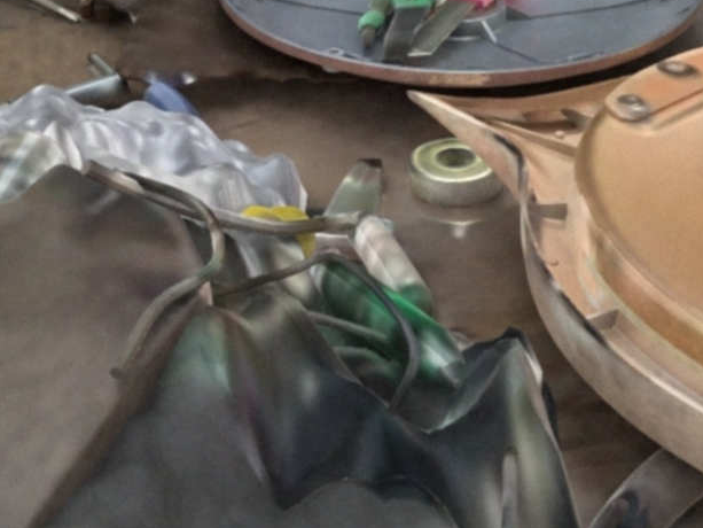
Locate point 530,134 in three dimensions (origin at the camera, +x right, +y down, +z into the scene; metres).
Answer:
(0.056, -0.040, 0.495)

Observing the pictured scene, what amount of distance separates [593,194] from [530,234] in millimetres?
20

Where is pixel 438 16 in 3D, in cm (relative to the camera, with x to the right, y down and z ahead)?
(3.6, -10.2, 64.9)

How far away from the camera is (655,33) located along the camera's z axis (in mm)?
626

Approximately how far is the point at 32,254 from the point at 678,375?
161 millimetres

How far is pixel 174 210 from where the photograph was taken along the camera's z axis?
1.258 ft

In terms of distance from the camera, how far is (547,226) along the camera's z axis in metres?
0.456

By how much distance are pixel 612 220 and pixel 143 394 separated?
0.503 feet

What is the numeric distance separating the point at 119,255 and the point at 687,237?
152 mm

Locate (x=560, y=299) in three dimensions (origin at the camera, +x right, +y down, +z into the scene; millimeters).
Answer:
(54, 9, 412)

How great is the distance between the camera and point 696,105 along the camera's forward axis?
1.568ft

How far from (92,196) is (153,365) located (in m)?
0.064

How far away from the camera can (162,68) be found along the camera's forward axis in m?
0.620

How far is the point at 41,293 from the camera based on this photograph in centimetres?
34.3

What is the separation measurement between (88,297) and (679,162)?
186 mm

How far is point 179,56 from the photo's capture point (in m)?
0.629

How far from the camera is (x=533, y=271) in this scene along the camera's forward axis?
0.432m

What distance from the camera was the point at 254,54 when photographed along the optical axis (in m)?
0.638
